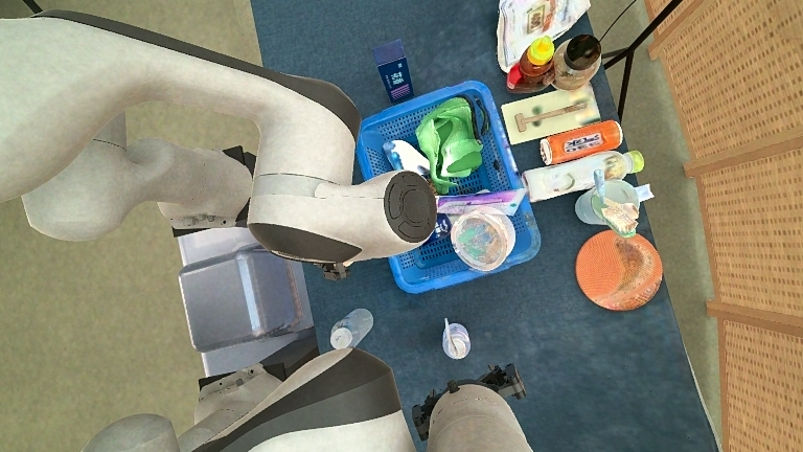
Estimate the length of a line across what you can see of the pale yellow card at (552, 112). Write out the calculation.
Actual span: about 18.5 cm
Opposite edges: (506, 125), (595, 101)
Apparent span = sqrt((595 - 506)^2 + (125 - 101)^2) = 92 px
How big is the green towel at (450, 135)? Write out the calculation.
Actual span: about 14.6 cm
Opposite edges: (439, 105), (465, 176)
Apparent span = sqrt((465 - 439)^2 + (176 - 105)^2) = 76 px
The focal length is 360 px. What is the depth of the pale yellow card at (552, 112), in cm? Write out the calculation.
Depth = focal length * actual span / apparent span = 360 * 18.5 / 92 = 72.4 cm
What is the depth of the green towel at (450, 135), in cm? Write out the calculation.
Depth = focal length * actual span / apparent span = 360 * 14.6 / 76 = 69.2 cm
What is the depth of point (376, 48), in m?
0.630
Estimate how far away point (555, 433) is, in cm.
70.7
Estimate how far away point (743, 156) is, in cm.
110.5
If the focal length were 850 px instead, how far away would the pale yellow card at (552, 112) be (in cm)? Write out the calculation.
Depth = focal length * actual span / apparent span = 850 * 18.5 / 92 = 170.9 cm
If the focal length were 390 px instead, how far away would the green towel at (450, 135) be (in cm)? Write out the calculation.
Depth = focal length * actual span / apparent span = 390 * 14.6 / 76 = 74.9 cm
